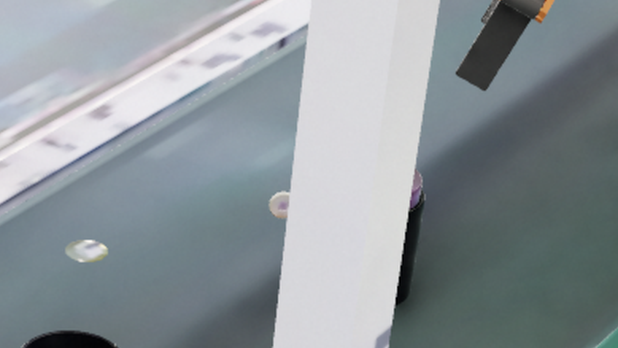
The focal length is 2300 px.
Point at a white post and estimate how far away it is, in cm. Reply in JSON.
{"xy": [364, 62], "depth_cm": 96.3}
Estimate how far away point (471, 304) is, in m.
1.51
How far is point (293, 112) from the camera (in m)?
1.71
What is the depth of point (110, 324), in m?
1.46
